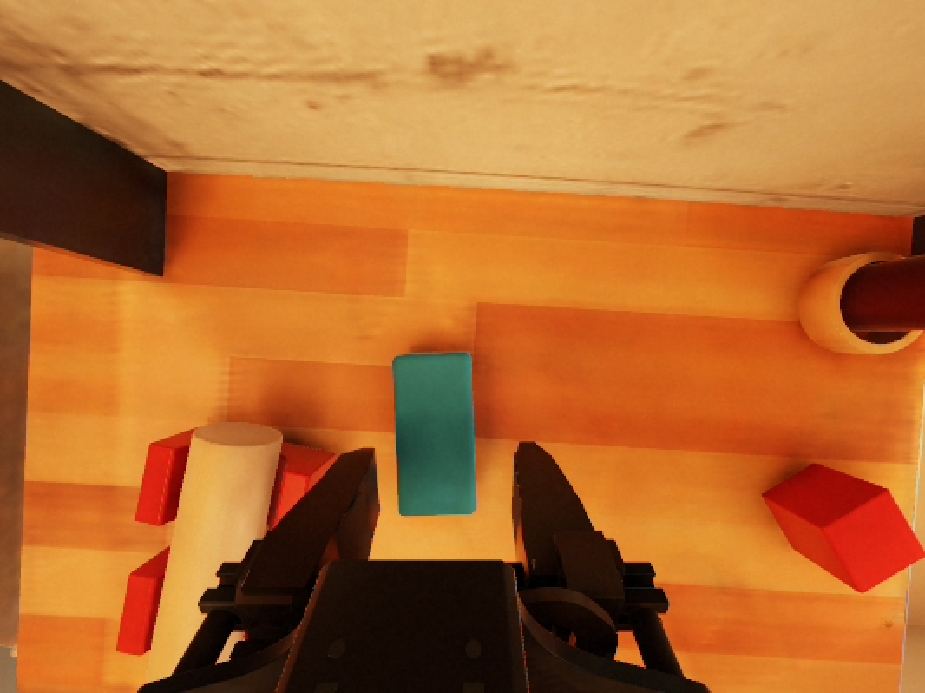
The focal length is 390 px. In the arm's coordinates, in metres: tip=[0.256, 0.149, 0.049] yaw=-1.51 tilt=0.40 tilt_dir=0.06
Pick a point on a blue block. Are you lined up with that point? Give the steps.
Blue block: at (441, 452)
Where the gripper would land: (446, 452)
Error right in the image ≈ -0.002 m
Error up in the image ≈ 0.000 m
Image right, in the arm's axes = (cos(yaw), sin(yaw)) = (cos(-1.51), sin(-1.51)) = (0.061, -0.998)
Image up, in the arm's axes = (-sin(yaw), cos(yaw)) = (0.998, 0.061)
Move = error right × image right + error up × image up = -0.002 × (0.061, -0.998) + 0.000 × (0.998, 0.061) = (0.000, 0.002) m
New position = tip + move = (0.256, 0.149) + (0.000, 0.002) = (0.256, 0.151) m
Distance to move = √(0.000² + 0.002²) = 0.002 m
Lined up (within 0.02 m)? 0.002 < 0.02, so yes
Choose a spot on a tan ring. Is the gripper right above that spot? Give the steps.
Tan ring: at (823, 322)
Where the gripper would land: (446, 452)
Error right in the image ≈ 0.153 m
Error up in the image ≈ 0.049 m
Image right, in the arm's axes = (cos(yaw), sin(yaw)) = (cos(-1.51), sin(-1.51)) = (0.061, -0.998)
Image up, in the arm's axes = (-sin(yaw), cos(yaw)) = (0.998, 0.061)
Move = error right × image right + error up × image up = 0.153 × (0.061, -0.998) + 0.049 × (0.998, 0.061) = (0.058, -0.150) m
New position = tip + move = (0.256, 0.149) + (0.058, -0.150) = (0.314, -0.001) m
Distance to move = √(0.058² + (-0.150)²) = 0.161 m
Lined up (within 0.02 m)? 0.161 ≥ 0.02, so no
